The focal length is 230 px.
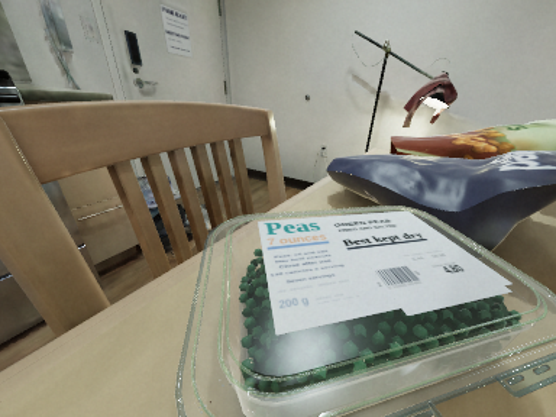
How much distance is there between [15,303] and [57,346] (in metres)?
1.177

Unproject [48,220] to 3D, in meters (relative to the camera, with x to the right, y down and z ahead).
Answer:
(-0.176, 0.010, 0.217)

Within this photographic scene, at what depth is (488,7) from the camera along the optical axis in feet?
3.982

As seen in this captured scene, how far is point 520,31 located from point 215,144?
2.010 meters

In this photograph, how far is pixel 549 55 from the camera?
1.123 meters

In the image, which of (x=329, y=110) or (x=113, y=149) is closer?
(x=113, y=149)

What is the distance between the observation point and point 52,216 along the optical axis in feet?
0.719

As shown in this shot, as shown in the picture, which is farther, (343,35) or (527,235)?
(343,35)

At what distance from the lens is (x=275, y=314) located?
0.312 ft

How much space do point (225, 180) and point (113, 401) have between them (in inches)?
14.74

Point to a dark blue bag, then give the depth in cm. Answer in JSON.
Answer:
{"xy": [500, 183], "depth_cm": 17.1}

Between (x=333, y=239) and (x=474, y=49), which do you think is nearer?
(x=333, y=239)

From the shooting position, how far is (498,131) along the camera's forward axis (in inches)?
14.21

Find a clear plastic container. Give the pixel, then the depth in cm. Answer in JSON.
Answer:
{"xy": [280, 306], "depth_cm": 9.9}

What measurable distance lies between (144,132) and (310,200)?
227 millimetres

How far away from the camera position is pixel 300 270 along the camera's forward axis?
0.390 feet

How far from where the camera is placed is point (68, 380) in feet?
0.426

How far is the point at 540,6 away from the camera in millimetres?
1087

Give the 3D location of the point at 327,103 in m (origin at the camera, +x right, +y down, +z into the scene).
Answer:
(0.478, -0.926, 1.975)
